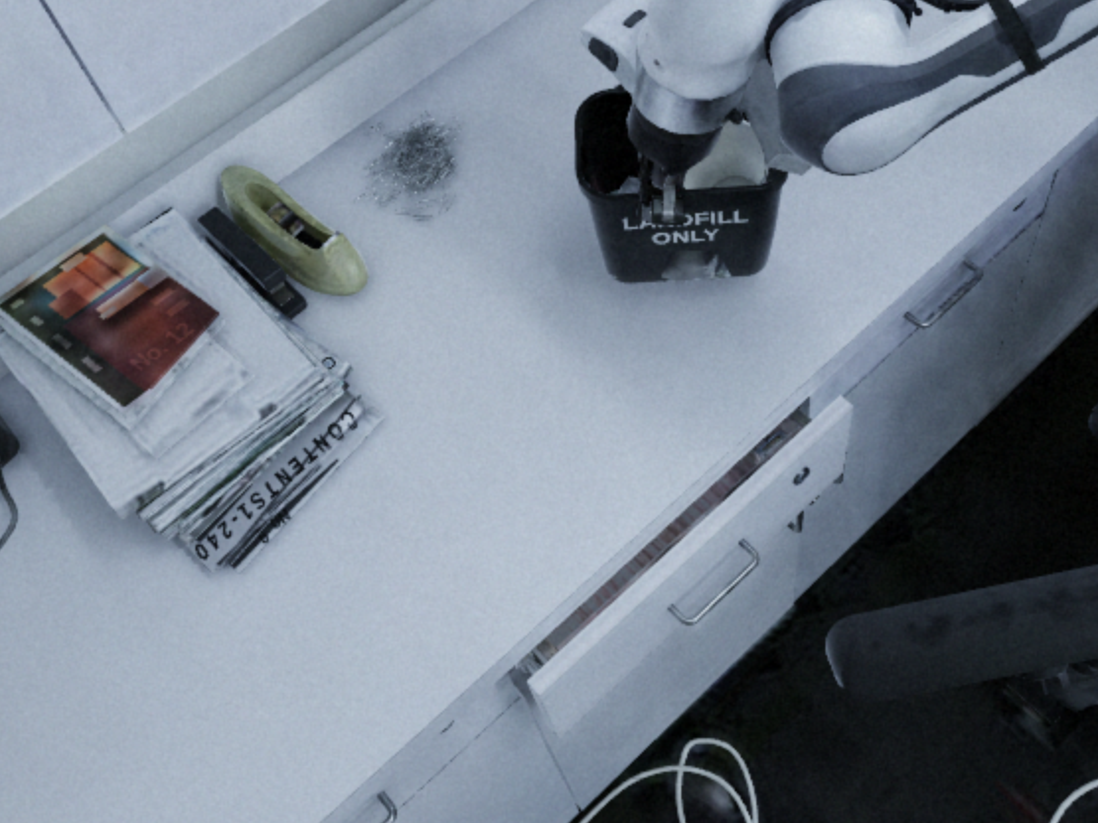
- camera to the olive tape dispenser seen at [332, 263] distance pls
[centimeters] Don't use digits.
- one hundred thirty-two centimetres
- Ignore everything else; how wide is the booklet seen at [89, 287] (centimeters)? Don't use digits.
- fourteen centimetres
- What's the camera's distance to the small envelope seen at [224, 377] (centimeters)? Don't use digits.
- one hundred twenty centimetres
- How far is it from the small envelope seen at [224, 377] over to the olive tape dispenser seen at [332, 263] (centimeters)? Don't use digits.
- eighteen centimetres
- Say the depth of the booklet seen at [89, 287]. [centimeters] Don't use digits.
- one hundred twenty-seven centimetres
